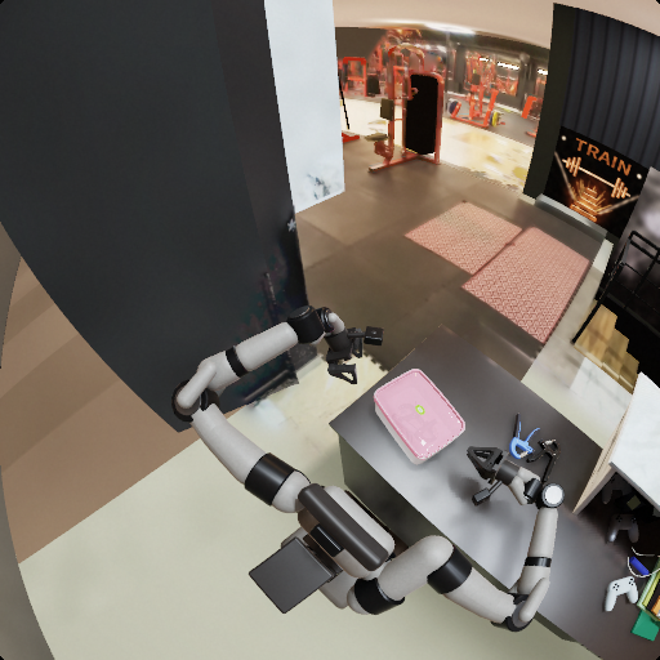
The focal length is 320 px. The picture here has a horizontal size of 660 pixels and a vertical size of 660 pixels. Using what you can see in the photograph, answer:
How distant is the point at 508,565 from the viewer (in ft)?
2.12

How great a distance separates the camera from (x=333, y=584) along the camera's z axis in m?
1.18

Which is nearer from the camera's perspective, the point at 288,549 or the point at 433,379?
the point at 288,549

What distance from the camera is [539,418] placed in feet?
3.06

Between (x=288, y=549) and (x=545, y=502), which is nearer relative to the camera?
(x=288, y=549)

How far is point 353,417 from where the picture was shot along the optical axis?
1.02 m

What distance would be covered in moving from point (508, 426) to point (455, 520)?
1.217 ft

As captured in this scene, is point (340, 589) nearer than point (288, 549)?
No

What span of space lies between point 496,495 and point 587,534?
385mm

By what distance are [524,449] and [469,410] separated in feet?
0.77

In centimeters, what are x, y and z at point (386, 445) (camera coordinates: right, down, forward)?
(17.5, 36.1, 94.5)

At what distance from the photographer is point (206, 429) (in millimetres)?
558

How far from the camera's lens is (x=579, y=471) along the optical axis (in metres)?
0.78

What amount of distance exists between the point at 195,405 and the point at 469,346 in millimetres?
1000

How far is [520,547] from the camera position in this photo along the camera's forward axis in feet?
2.21

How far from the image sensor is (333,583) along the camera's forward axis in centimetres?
118.3

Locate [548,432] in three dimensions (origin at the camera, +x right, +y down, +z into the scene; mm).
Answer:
(763, 358, 894)
